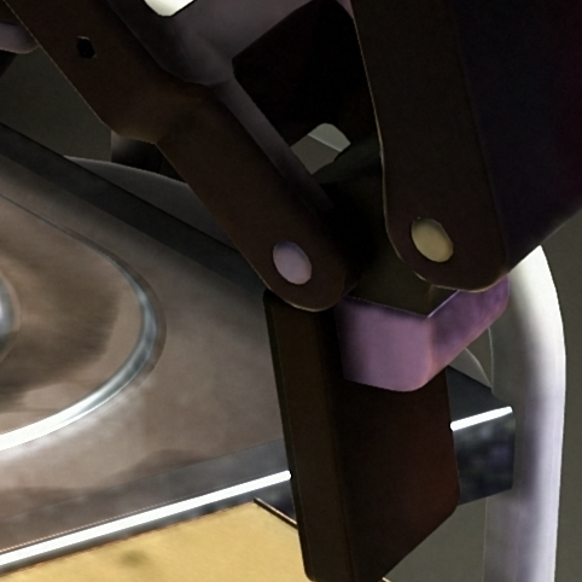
Comparing point 97,261 and point 359,429, the more distant object is point 97,261.
The distance between the lens and point 473,172 is 39 cm.
Measured from the camera, point 42,425 sits behind point 353,233 by 54 cm.
Point 131,222 sits 107 cm from the camera.
